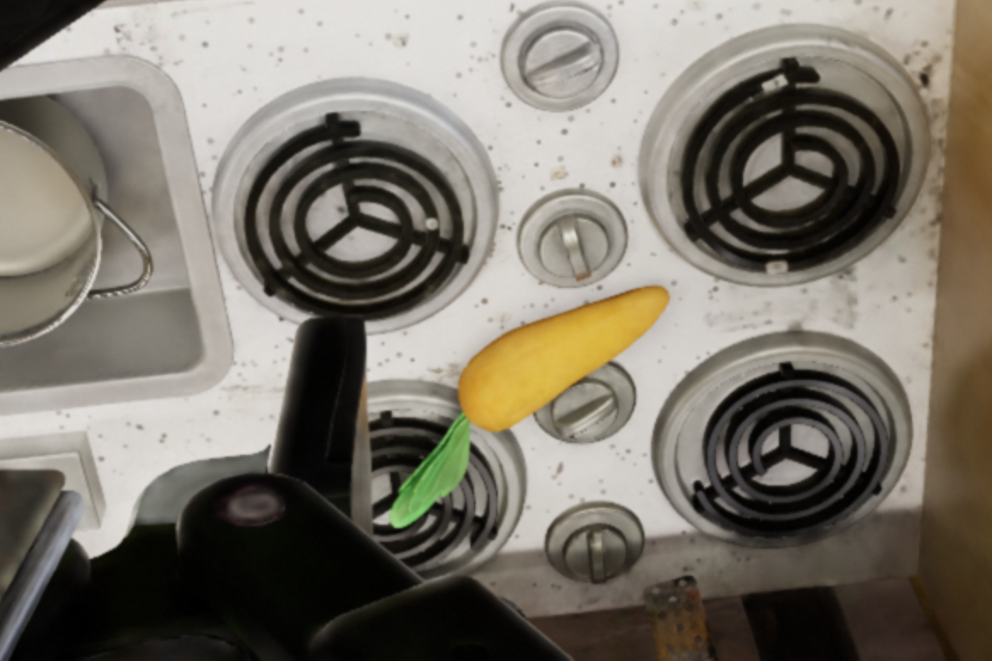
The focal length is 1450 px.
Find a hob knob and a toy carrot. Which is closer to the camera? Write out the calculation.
Hob knob: pixel (580, 556), depth ≈ 77.4 cm
Toy carrot: pixel (490, 396), depth ≈ 69.2 cm
Comparison: 69.2 < 77.4
Closer to the camera: toy carrot
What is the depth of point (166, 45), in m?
0.646
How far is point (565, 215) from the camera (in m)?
0.684
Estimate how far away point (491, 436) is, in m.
0.738
